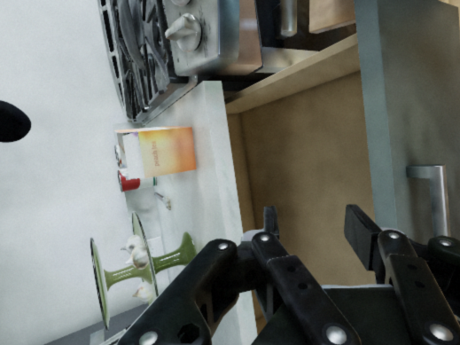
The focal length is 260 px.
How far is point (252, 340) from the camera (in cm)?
50.3
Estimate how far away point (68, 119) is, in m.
0.880
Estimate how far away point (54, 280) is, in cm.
86.2
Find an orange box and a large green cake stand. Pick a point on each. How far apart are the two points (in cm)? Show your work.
Orange box: pixel (179, 153), depth: about 52.3 cm
Large green cake stand: pixel (186, 248), depth: about 66.9 cm
Offset across the image: about 23.6 cm
Depth offset = 66.9 - 52.3 = 14.6 cm
Total distance = sqrt(offset across the image^2 + depth offset^2) = sqrt(23.6^2 + 14.6^2) = 27.8 cm
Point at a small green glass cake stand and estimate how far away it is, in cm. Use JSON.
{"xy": [100, 287], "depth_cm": 53.4}
